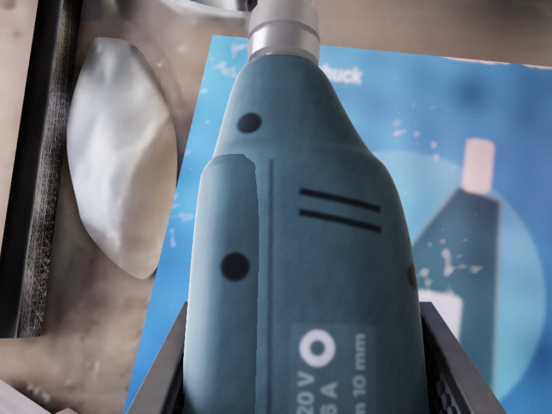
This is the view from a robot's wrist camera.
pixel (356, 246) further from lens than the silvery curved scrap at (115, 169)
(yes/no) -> No
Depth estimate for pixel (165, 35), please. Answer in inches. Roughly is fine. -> 11
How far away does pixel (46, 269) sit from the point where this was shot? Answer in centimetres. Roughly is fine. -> 24
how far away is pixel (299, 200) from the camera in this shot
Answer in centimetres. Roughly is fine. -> 10
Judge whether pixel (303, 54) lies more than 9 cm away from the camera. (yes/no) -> Yes
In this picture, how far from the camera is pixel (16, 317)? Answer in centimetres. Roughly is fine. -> 22
